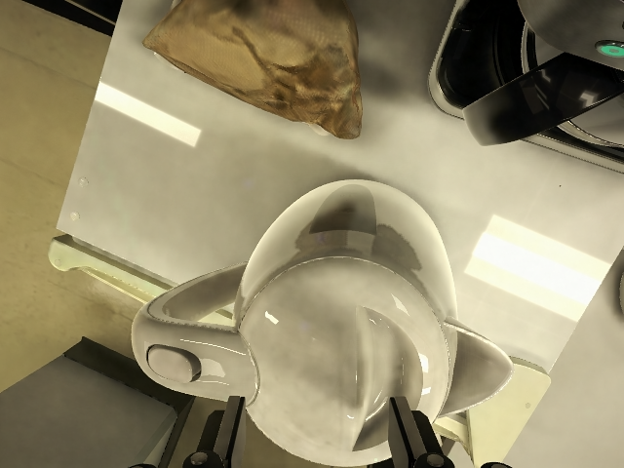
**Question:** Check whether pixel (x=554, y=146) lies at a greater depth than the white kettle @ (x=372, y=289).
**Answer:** Yes.

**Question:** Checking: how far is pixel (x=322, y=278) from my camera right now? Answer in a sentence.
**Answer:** It's about 206 millimeters away.

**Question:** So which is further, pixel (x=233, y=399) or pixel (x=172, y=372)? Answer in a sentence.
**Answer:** Pixel (x=172, y=372) lies farther out.

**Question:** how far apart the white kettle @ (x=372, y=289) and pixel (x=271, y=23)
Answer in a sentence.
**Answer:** My estimate is 214 millimeters.

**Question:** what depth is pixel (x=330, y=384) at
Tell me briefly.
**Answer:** Maybe 199 millimeters.

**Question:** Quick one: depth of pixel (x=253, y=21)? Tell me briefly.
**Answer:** Depth: 314 millimeters.

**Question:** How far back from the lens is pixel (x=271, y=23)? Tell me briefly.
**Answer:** 316 millimeters or so.

